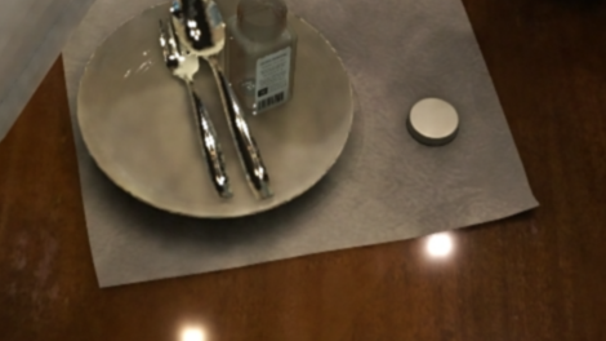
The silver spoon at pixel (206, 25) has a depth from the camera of 1008 mm.
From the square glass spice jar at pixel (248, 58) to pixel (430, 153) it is 174 mm.
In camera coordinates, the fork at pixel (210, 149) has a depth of 943 mm.
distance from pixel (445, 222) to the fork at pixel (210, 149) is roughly 193 mm
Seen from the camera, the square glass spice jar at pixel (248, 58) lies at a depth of 905 mm.
